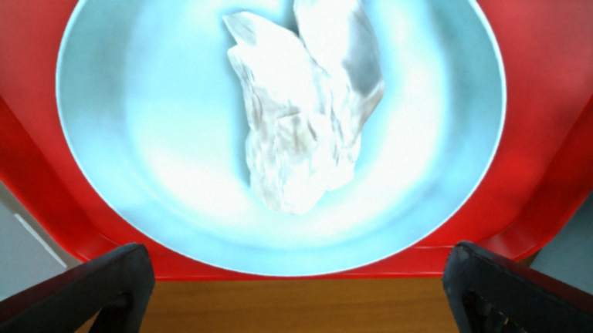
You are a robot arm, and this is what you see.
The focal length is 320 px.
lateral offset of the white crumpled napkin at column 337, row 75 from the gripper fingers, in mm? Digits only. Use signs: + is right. +15
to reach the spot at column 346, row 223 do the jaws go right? yes
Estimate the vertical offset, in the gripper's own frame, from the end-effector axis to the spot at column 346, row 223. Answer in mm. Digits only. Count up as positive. -56
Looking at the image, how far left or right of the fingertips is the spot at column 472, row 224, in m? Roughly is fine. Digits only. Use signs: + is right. +0.11
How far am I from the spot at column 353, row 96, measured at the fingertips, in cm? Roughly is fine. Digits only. 7
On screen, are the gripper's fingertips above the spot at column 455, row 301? yes
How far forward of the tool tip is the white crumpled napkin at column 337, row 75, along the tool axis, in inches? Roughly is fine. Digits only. 2
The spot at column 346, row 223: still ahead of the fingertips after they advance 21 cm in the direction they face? no
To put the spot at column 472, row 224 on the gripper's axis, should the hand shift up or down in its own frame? down
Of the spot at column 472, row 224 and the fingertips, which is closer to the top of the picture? the spot at column 472, row 224
